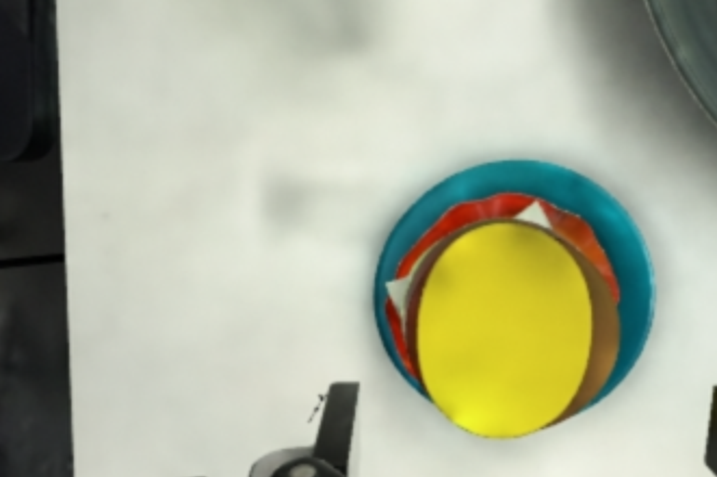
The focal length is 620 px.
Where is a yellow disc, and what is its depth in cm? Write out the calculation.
Location: (510, 384)
Edges: (504, 223), (504, 437)
Apparent span = 437 - 223 = 214 px
True span ≈ 7.0 cm
Distance from the camera = focal length × true span / apparent span = 620 × 7.0 / 214 = 20.3 cm
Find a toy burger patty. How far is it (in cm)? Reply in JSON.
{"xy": [601, 317], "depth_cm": 19.2}
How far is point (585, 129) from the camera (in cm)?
22.4
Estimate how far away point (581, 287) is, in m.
0.188
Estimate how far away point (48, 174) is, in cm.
105.7
